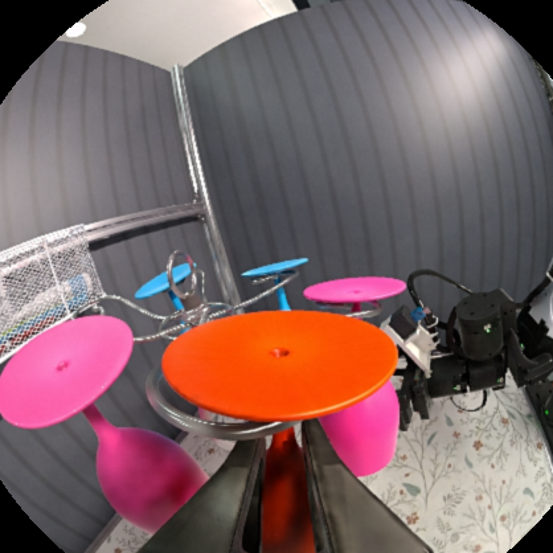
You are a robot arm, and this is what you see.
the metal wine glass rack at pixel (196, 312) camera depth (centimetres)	14.9
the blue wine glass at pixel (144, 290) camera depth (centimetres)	22.7
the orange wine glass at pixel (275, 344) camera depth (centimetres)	8.1
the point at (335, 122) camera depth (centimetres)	43.0
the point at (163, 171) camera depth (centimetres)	49.7
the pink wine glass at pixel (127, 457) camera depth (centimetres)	8.0
